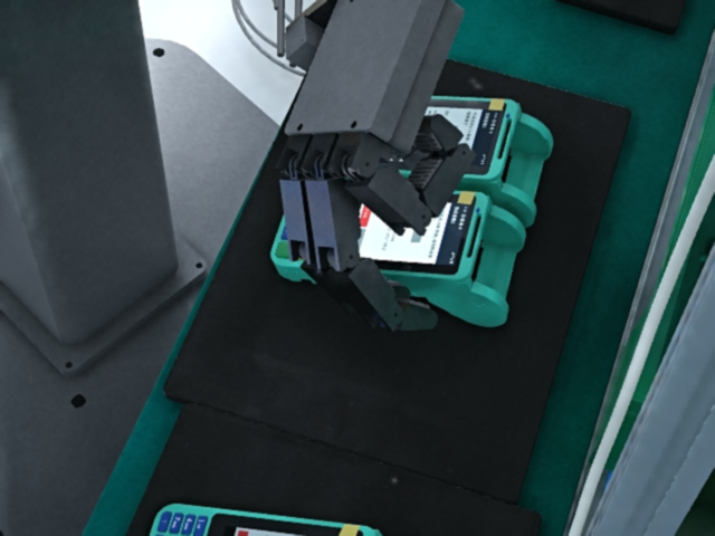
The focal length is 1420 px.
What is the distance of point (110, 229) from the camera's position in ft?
4.056

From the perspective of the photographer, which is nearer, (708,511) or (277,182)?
(708,511)

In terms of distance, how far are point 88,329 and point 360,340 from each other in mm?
411

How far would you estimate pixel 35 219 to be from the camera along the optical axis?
3.769ft

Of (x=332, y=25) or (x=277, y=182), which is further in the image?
(x=277, y=182)

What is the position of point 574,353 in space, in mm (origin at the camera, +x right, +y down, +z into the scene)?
(155, 61, 1013)

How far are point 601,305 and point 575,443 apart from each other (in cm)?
11.4

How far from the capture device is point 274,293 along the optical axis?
40.15 inches

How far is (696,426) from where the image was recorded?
20.52 inches

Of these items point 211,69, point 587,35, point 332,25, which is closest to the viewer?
point 332,25

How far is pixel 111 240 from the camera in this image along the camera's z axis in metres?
1.250

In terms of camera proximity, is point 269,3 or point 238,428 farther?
point 269,3

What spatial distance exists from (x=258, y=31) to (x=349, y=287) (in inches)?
48.56

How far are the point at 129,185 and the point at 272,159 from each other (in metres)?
0.185

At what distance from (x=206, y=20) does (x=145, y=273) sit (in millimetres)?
844

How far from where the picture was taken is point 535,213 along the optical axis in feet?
3.407

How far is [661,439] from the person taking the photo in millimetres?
526

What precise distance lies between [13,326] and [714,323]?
3.303 feet

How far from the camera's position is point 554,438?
0.979 meters

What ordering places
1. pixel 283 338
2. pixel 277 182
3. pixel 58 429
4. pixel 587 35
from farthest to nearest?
pixel 58 429
pixel 587 35
pixel 277 182
pixel 283 338

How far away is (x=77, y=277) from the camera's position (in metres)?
1.250

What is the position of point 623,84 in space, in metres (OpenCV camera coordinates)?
(0.214, -0.148, 1.143)

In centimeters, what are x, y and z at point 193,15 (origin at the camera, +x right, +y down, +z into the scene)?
(-24.1, -37.3, 209.8)
